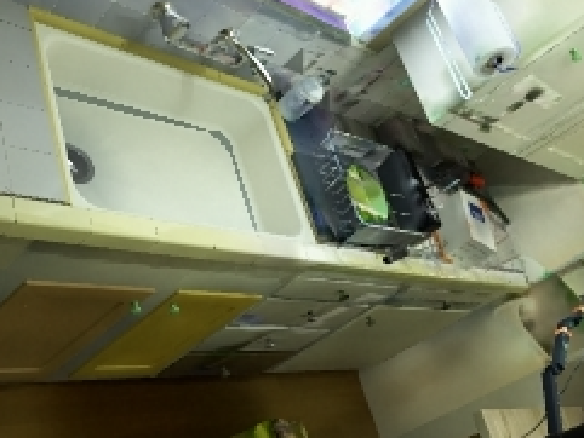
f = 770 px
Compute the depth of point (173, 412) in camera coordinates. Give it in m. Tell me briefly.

Roughly 2.56 meters.

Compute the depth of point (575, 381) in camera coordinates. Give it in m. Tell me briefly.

Roughly 2.67 meters.

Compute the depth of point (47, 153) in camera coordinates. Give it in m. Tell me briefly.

Roughly 1.51 meters.

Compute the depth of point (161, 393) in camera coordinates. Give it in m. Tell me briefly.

Roughly 2.57 meters.

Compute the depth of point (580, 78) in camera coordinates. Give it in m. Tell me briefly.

Roughly 2.05 meters.

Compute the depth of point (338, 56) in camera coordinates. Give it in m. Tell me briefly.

Roughly 2.18 meters.

